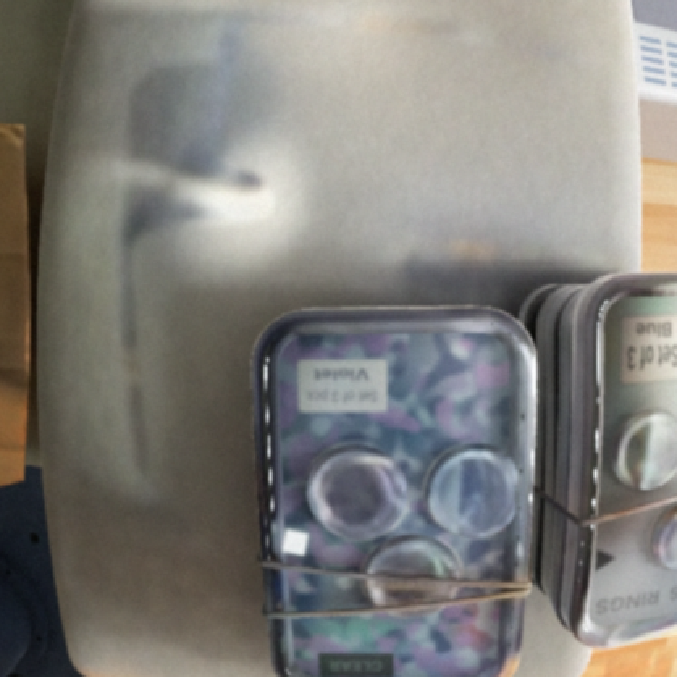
Could you tell me how far apart the spot at x=254, y=248 and the spot at x=372, y=16 really are?
Answer:
0.078 meters
What's the camera's distance to the spot at x=254, y=248?
Answer:
0.160 meters
Give me the depth of the spot at x=372, y=16.
Answer:
0.152 meters
I need to know if the spot at x=474, y=228 is closer than 0.38 meters to the camera.
Answer:
Yes
